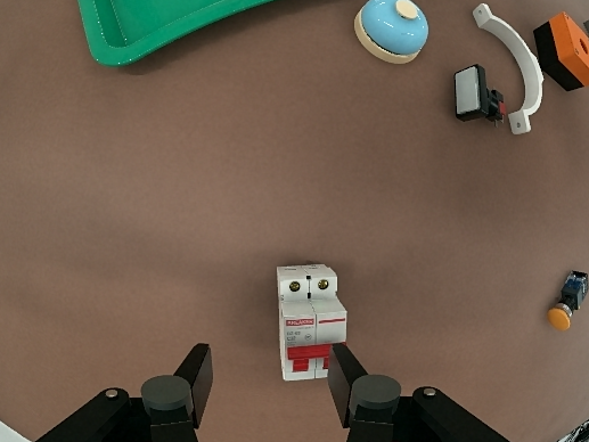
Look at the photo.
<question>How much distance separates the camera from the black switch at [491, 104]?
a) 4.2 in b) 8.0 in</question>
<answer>b) 8.0 in</answer>
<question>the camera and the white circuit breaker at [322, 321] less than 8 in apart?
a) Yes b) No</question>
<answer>a) Yes</answer>
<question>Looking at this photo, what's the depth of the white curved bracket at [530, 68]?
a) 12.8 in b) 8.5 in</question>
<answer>b) 8.5 in</answer>
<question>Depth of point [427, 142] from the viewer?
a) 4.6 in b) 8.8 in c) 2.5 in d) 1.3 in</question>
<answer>b) 8.8 in</answer>
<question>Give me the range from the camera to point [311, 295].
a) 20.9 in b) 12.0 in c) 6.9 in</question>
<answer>c) 6.9 in</answer>
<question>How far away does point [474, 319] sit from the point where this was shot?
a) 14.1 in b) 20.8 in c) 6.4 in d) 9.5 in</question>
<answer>d) 9.5 in</answer>
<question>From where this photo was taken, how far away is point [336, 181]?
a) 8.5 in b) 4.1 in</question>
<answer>a) 8.5 in</answer>
